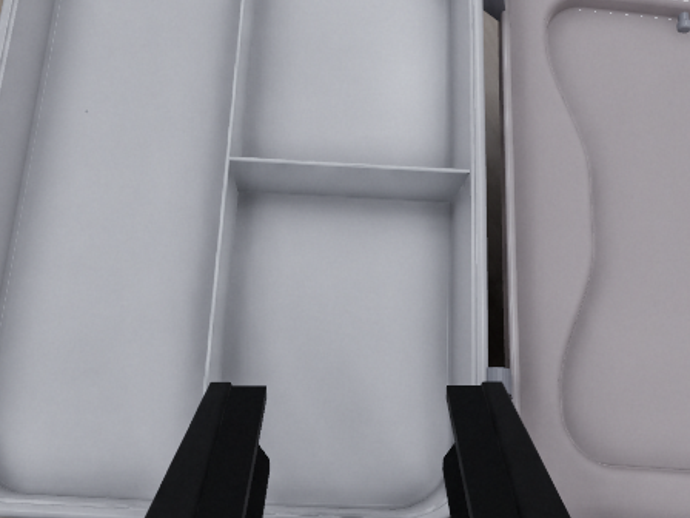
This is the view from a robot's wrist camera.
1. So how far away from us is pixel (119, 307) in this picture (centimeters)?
26.9cm
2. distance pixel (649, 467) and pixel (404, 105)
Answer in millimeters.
145mm
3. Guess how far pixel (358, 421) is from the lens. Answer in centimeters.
25.9cm
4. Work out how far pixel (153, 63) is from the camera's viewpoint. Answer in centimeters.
29.8cm
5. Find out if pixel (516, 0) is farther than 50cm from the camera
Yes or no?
no
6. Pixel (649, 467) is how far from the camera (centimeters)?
26.4cm
